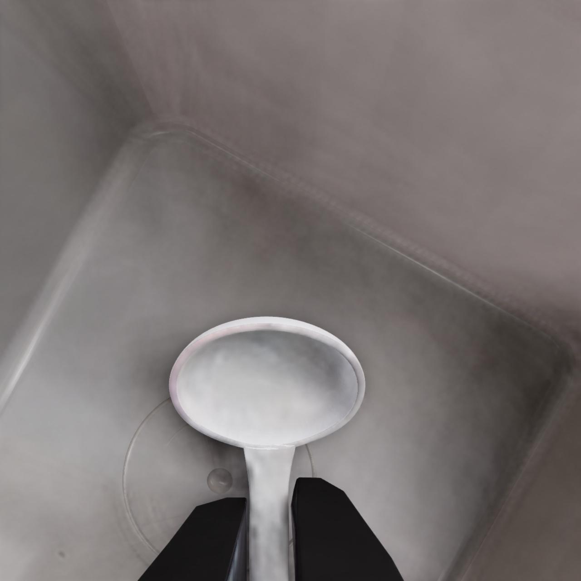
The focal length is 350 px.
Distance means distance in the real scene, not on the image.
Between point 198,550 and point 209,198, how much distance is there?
0.086m

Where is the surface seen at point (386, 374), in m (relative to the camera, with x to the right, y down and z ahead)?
(0.029, 0.025, 0.105)

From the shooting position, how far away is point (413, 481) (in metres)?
0.105

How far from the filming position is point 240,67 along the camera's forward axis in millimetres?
73

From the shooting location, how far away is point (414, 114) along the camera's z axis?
0.063m

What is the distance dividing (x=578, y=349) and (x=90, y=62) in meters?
0.145

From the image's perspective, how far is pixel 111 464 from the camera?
104 mm

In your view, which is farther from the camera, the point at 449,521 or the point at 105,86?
the point at 449,521

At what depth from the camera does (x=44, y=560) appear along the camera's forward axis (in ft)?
0.342

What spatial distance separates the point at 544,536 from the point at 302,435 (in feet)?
0.229

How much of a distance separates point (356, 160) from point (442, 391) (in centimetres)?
7.1

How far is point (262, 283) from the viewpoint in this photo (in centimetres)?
10.4

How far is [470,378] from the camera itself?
0.105 metres

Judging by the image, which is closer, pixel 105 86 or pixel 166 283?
pixel 105 86

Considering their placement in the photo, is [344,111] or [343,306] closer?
[344,111]

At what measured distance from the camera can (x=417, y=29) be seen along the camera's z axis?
0.050 m

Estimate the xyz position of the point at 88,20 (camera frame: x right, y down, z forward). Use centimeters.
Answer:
(-3.9, -5.2, 6.7)
